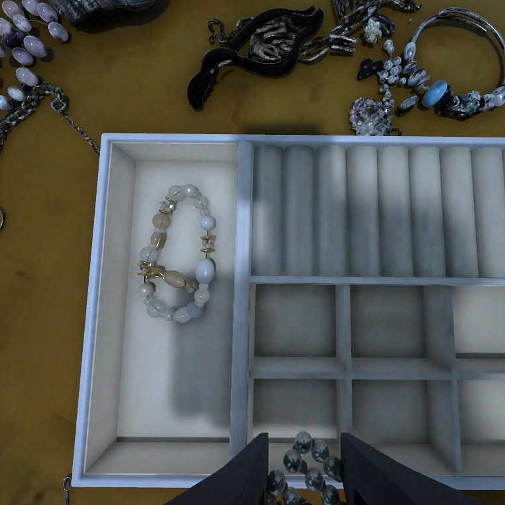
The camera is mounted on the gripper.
If the gripper moves 60 millimeters in the direction it points, is it still short of the pale bead bracelet at (159, 310), or not? Answer yes or no.
=> no
If the gripper moves 49 millimeters in the direction it points, is it still short of the silver bangle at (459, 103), or not? Answer yes or no.
=> no
If the gripper moves 17 millimeters in the direction it points, is it still short of the black cord jewelry at (273, 58), or not? Answer yes or no.
=> yes
The gripper should point straight at the black cord jewelry at (273, 58). How far must it move in each in-plane direction? In millimetres, please. Reply in plain English.
=> In the wrist camera view, aligning the jaws with the black cord jewelry at (273, 58) takes a move of 14 millimeters to the left and 184 millimeters up.
